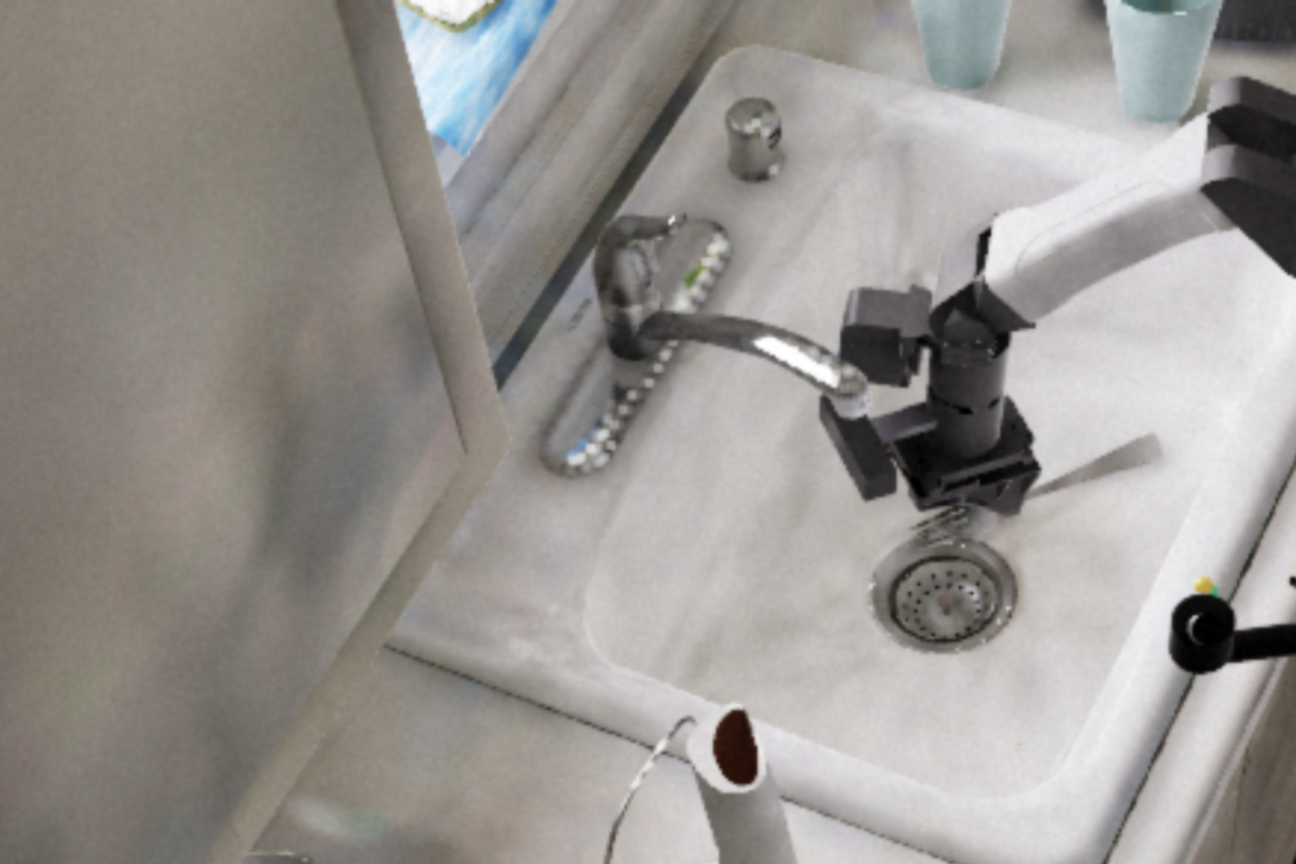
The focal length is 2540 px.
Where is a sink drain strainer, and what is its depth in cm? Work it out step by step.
Position in the image: (945, 605)
Endpoints: (913, 632), (977, 568)
Size in pixels = sqrt((977 - 913)^2 + (632 - 568)^2) = 91 px
Real size: about 7.4 cm
Distance from the camera = focal length * real size / size in pixels = 2540 * 7.4 / 91 = 206.5 cm
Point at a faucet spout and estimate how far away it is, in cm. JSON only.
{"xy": [711, 329], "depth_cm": 178.3}
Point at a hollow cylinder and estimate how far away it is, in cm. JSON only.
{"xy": [711, 744], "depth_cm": 139.8}
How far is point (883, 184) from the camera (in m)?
2.037
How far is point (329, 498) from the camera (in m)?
1.152
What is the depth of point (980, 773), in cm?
189.8
